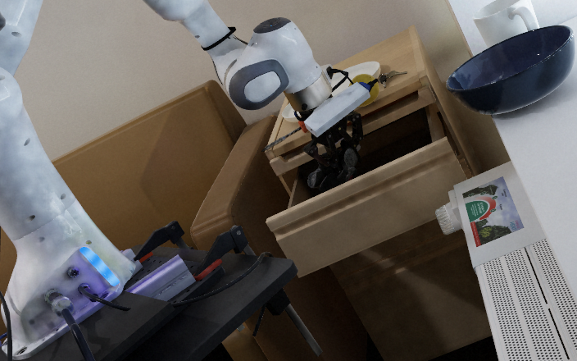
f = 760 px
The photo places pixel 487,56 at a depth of 1.131m.
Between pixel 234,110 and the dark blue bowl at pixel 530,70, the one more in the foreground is the dark blue bowl at pixel 530,70.
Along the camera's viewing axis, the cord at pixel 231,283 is 1.053m out.
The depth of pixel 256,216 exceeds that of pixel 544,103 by 0.689m.
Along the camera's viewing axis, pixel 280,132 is 1.784m out.
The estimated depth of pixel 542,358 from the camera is 0.827m.
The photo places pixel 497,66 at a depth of 1.130m.
